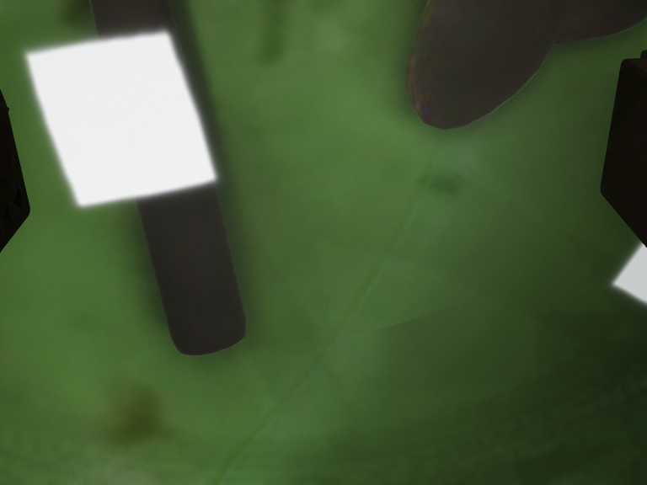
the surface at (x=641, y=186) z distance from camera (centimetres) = 8.9
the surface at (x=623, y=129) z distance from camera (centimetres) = 9.3
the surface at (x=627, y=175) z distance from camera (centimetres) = 9.3
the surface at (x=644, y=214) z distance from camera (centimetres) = 8.8
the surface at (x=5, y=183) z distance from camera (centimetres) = 9.5
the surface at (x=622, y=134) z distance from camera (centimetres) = 9.3
